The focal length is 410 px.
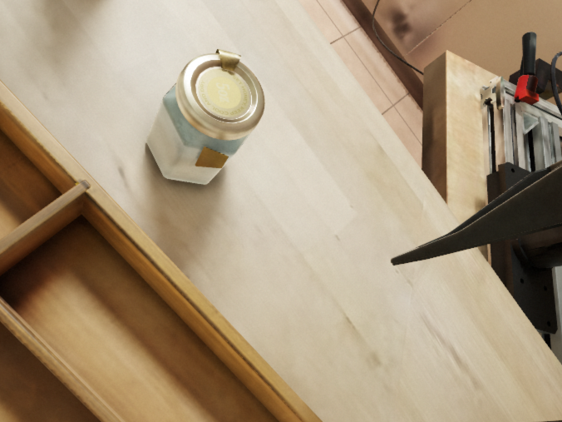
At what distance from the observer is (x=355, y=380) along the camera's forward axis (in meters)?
0.305

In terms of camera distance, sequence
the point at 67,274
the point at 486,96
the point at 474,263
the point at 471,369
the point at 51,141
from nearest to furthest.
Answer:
the point at 51,141 < the point at 67,274 < the point at 471,369 < the point at 474,263 < the point at 486,96

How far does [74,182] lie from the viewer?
0.666 feet

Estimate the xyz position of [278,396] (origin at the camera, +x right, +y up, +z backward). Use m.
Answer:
(-0.001, -0.098, -0.222)

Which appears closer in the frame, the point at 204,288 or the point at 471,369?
the point at 204,288

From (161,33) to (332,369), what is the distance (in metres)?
0.277

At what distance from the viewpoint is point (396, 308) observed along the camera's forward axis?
33.9 centimetres

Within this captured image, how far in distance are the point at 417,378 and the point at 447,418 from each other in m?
0.040

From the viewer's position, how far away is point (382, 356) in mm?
321

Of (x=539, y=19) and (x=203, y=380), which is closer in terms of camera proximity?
(x=203, y=380)

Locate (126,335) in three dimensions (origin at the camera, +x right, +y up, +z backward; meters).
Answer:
(-0.088, -0.071, -0.234)

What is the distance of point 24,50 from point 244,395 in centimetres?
25.9

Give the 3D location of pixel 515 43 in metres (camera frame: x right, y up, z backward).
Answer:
(0.807, 0.576, -1.434)

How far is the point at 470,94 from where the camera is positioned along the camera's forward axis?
62.5 cm

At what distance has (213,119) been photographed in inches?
8.44

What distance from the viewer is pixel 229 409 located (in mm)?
250

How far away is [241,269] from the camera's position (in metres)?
0.286

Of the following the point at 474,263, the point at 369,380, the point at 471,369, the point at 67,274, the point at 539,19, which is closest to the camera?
the point at 67,274

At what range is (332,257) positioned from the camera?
323mm

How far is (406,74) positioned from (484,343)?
5.427 feet

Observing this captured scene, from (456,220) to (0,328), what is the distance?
0.368 metres

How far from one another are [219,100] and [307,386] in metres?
0.198
